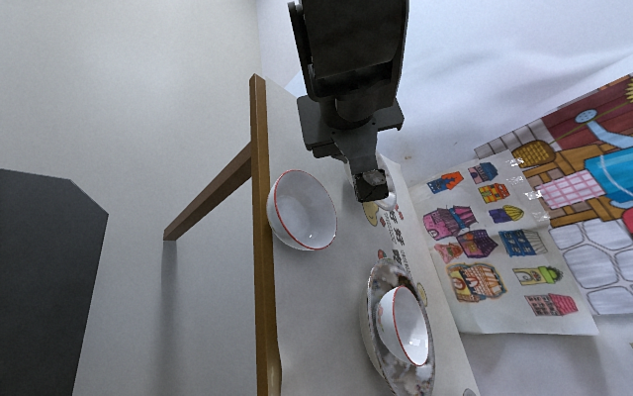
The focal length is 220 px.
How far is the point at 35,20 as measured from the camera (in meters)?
0.660

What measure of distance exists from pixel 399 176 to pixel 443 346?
387 mm

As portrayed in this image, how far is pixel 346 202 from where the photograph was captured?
0.344m

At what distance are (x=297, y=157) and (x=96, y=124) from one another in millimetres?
765

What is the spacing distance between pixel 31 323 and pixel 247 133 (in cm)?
95.6

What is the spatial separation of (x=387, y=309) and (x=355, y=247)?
0.087m

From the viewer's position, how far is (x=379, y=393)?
23.5 centimetres

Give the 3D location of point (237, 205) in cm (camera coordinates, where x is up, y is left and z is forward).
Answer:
(-3.1, 32.8, 91.1)

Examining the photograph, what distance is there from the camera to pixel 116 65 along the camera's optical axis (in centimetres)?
77.9

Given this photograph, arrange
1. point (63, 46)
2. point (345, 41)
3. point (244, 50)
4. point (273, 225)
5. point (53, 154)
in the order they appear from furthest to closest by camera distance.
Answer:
point (244, 50), point (63, 46), point (53, 154), point (273, 225), point (345, 41)

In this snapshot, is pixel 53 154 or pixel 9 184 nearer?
pixel 9 184

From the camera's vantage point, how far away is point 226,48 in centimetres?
127.3

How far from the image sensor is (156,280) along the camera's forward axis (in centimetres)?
62.4

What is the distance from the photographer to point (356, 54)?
0.477 feet

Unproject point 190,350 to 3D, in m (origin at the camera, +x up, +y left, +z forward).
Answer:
(-0.431, 0.355, 0.616)

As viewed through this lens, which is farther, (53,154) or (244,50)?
(244,50)

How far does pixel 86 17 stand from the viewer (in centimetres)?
77.2

